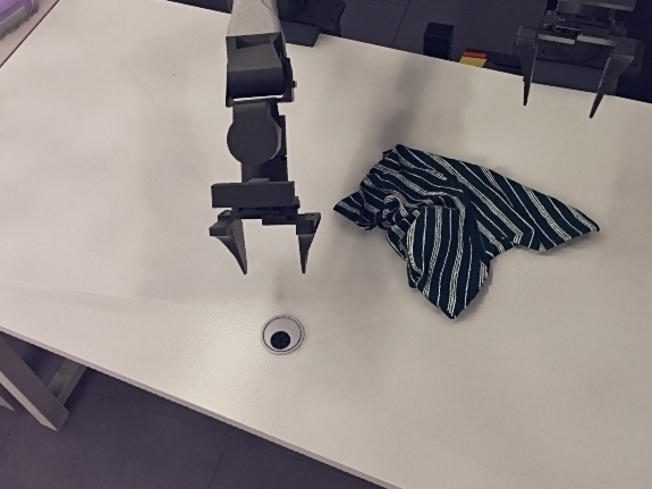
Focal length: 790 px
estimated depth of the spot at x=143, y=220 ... 1.19 m.
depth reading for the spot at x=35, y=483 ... 1.74 m.
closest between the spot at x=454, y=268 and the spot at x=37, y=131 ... The spot at x=454, y=268.
